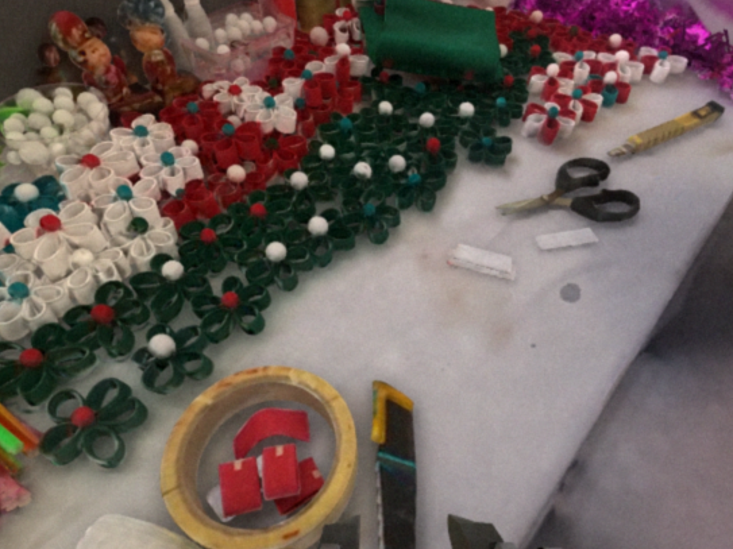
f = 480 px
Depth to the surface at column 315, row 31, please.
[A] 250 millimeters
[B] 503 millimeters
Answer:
[B] 503 millimeters
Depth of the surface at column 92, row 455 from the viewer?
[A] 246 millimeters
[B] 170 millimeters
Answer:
[A] 246 millimeters
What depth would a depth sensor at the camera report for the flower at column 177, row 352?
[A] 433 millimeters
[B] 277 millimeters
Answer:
[B] 277 millimeters
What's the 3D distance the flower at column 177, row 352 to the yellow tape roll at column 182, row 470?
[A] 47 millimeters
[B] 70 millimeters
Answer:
[B] 70 millimeters
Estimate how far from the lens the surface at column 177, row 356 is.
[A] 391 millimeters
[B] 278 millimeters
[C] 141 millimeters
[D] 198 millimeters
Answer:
[B] 278 millimeters
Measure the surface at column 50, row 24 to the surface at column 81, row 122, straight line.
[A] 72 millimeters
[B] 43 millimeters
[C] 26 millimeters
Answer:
[A] 72 millimeters
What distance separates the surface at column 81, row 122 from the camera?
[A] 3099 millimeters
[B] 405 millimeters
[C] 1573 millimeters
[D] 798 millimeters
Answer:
[B] 405 millimeters
